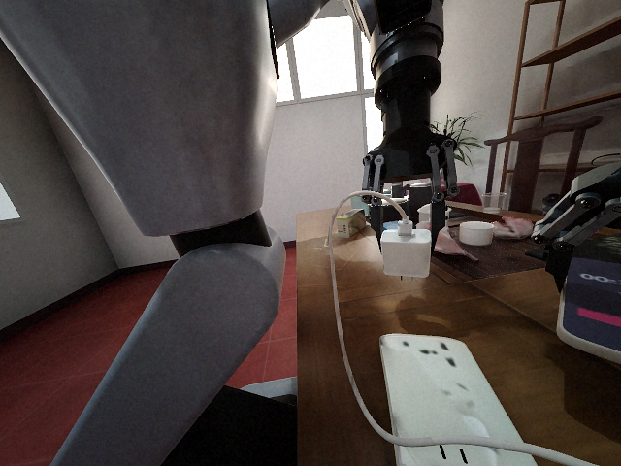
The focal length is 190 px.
1. Check if the white charging cable at x=559, y=459 is closer to camera than the tissue box at x=352, y=222. Write 1 for yes and 0 for no.
1
2. camera distance: the white charger adapter at x=411, y=256 less than the spot at pixel x=167, y=417? Write 1 for yes and 0 for no.
1
3. Distance between the spot at pixel x=276, y=56 and the tissue box at x=352, y=222 please
(Unit: cm)
53 cm
4. how much behind the white tea cup at x=471, y=235 is the green potted plant at x=444, y=132
(Unit: cm)
108 cm
5. Tell me the distance from the viewpoint to the spot at pixel x=276, y=56. (Unit: cm)
21 cm
